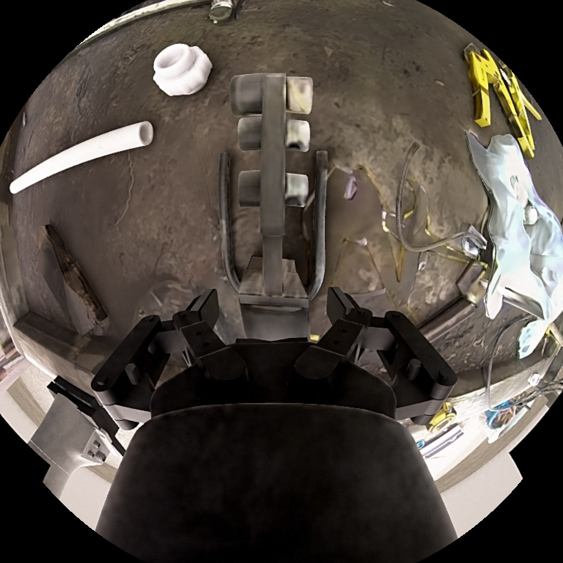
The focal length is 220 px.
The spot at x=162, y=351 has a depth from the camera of 10 cm.
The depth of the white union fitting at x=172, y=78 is 13 cm.
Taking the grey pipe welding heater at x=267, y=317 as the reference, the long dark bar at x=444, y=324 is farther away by 12 cm.
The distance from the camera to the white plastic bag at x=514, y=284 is 16 cm.
